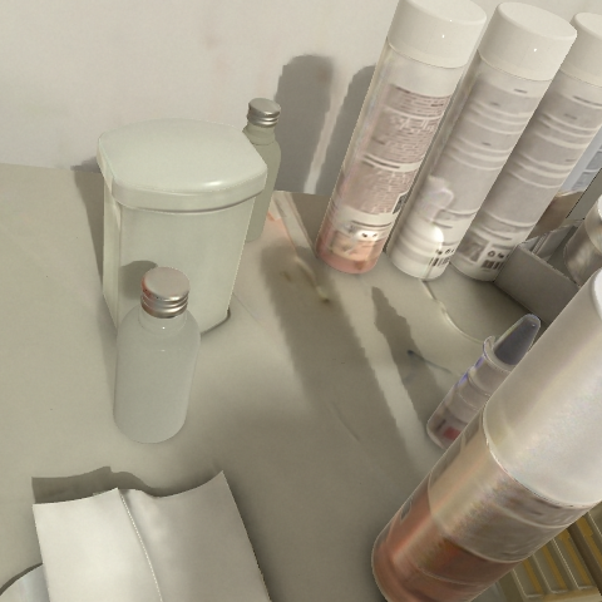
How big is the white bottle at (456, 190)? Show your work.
Real span ≈ 15.4 cm
Edge pixels: (416, 277), (510, 74)
Span in the image = √((510 − 416)² + (277 − 74)²) = 224 px
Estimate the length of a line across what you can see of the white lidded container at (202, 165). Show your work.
Real span ≈ 8.3 cm
Edge pixels: (99, 165), (267, 165)
Span in the image = 267 − 99 = 168 px
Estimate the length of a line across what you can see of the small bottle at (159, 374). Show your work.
Real span ≈ 3.6 cm
Edge pixels: (115, 370), (193, 378)
Span in the image = √((193 − 115)² + (378 − 370)²) = 78 px
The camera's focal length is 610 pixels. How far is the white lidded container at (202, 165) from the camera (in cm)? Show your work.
Distance = focal length × real span / span in the image = 610 × 8.3 / 168 = 30.1 cm
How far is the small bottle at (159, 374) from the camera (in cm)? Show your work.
Distance = focal length × real span / span in the image = 610 × 3.6 / 78 = 28.2 cm
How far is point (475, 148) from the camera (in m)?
0.373
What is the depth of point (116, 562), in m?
0.252
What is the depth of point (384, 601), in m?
0.281
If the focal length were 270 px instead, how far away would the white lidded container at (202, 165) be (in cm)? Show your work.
Distance = focal length × real span / span in the image = 270 × 8.3 / 168 = 13.3 cm
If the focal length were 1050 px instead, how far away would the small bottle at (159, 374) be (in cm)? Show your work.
Distance = focal length × real span / span in the image = 1050 × 3.6 / 78 = 48.5 cm
